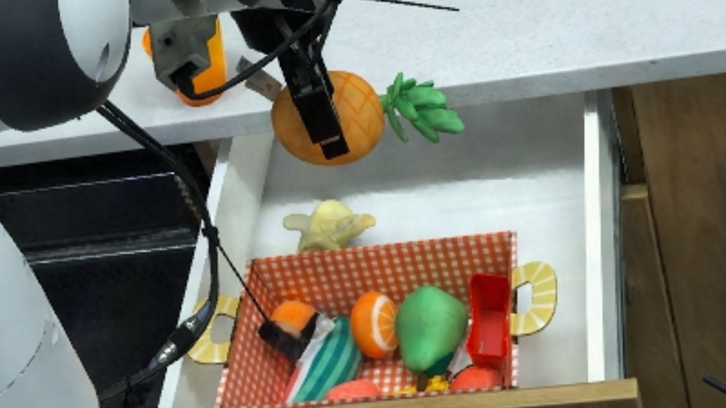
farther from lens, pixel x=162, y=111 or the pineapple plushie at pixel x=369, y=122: pixel x=162, y=111
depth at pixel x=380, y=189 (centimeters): 156
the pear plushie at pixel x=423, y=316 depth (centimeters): 133
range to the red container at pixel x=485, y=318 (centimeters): 135
